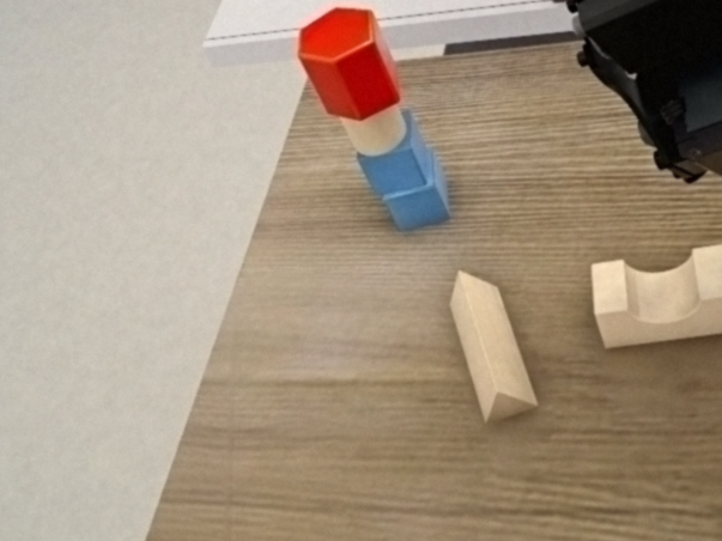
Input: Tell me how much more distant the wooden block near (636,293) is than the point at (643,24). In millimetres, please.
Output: 243 millimetres
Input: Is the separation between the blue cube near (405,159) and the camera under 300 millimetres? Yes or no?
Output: no
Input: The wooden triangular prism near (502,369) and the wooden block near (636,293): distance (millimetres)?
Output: 70 millimetres
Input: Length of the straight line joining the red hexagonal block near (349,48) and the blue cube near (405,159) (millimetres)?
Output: 78 millimetres
